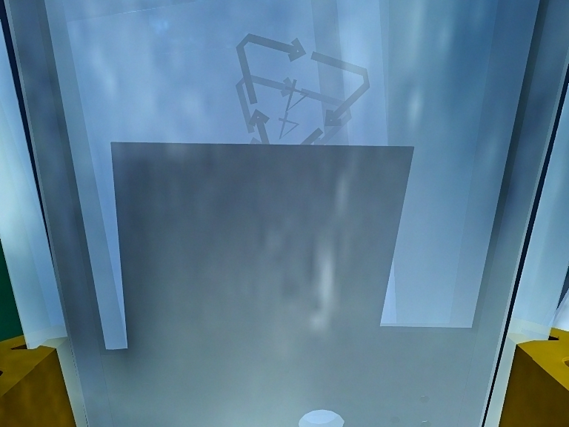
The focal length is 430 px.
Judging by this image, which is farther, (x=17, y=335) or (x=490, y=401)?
(x=17, y=335)

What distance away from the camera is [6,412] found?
0.201 ft

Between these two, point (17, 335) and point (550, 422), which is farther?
point (17, 335)

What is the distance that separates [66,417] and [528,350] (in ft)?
0.27

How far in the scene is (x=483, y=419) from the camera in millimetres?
78

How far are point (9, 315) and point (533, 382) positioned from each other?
15.1 cm

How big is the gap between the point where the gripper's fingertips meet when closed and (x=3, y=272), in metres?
0.10

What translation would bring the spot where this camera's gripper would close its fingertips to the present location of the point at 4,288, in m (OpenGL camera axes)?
(-0.091, 0.001, -0.048)

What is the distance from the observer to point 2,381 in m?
0.07

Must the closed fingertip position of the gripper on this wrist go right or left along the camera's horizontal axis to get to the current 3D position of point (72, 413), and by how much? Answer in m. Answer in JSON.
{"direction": "left", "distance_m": 0.040}

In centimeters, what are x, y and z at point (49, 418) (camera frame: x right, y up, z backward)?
(-3.9, -3.4, -7.2)

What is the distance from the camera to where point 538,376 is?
0.217 feet

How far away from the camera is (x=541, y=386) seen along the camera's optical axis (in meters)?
0.07

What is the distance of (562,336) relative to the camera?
0.08m

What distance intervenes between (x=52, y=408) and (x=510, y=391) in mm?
79

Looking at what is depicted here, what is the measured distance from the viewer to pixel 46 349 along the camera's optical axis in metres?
0.07

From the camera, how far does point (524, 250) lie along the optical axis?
65 mm

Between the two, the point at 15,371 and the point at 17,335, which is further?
the point at 17,335

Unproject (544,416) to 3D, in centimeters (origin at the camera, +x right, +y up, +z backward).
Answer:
(3.9, -3.0, -6.5)

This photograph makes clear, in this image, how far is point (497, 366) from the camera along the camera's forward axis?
7.4 centimetres

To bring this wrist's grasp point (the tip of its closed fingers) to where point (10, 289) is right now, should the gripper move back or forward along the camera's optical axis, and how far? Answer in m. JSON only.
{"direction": "forward", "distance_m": 0.048}

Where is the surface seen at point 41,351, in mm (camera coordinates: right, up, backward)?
(-42, -24, -74)
